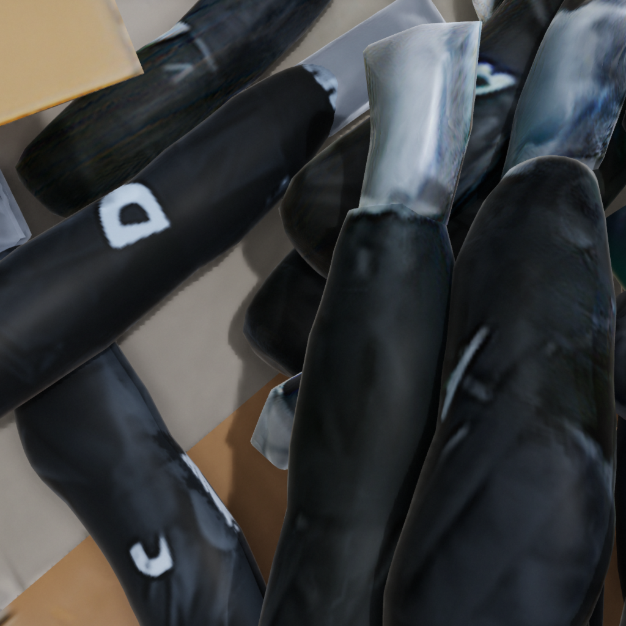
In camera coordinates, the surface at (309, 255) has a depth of 11.3 inches.
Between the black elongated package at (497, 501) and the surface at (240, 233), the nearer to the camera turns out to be the black elongated package at (497, 501).
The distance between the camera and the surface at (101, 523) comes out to 11.4 inches.
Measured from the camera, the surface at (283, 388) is 11.0 inches away.
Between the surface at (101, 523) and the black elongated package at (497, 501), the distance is 7.2 inches.
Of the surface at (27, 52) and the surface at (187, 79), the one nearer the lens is the surface at (27, 52).
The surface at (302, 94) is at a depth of 12.5 inches.
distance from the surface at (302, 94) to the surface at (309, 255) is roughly 3.3 inches
